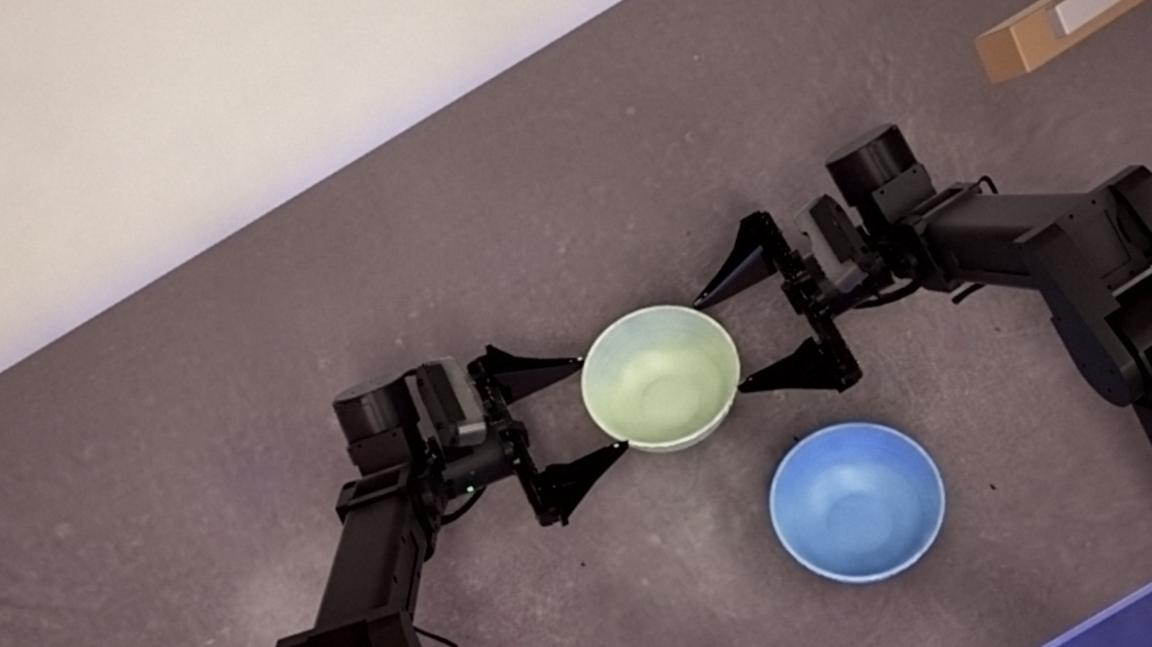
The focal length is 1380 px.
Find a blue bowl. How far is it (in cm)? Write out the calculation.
Position in the image: (884, 512)
Edge pixels: (769, 502), (944, 502)
Span in pixels = 944 - 769 = 175 px
True span ~ 13.5 cm
Distance from the camera = focal length * true span / span in pixels = 1380 * 13.5 / 175 = 106.5 cm
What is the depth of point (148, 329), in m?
1.433
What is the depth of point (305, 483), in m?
1.303
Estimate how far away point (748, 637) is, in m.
1.129
